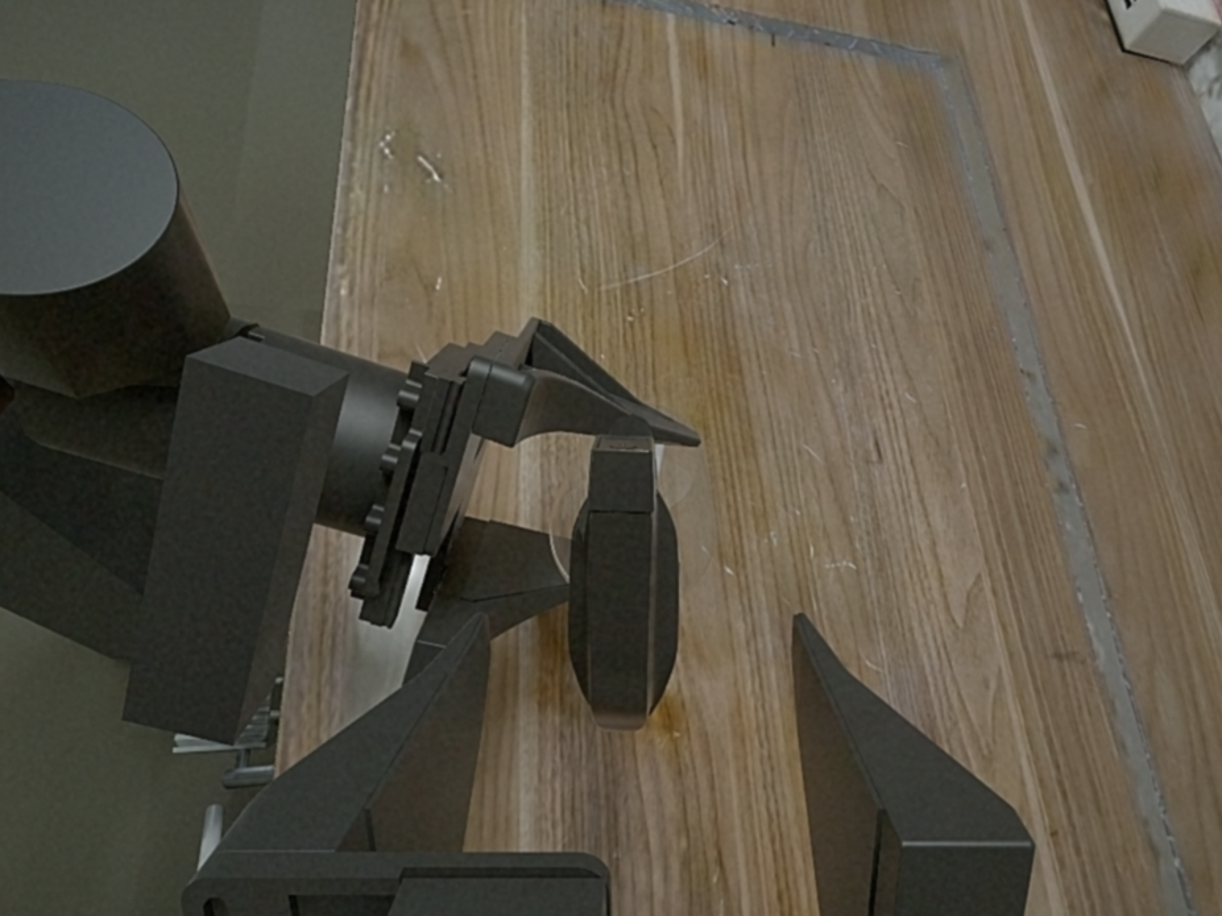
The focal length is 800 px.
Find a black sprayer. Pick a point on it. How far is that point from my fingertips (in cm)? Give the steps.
Where the fingertips would meet: at (640, 635), depth ≈ 19.5 cm
Black sprayer: at (612, 641), depth ≈ 19.9 cm
Ahead = object depth − fingertip depth = 19.9 − 19.5 = 0.4 cm
Right of the fingertips ≈ -0.7 cm
Down from the fingertips ≈ 0.2 cm
Distance = √(ahead² + right² + down²) = √(0.4² + (-0.7)² + 0.2²) = 0.8 cm
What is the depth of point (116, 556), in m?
0.754
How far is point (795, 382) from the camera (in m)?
0.506
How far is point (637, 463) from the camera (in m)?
0.185
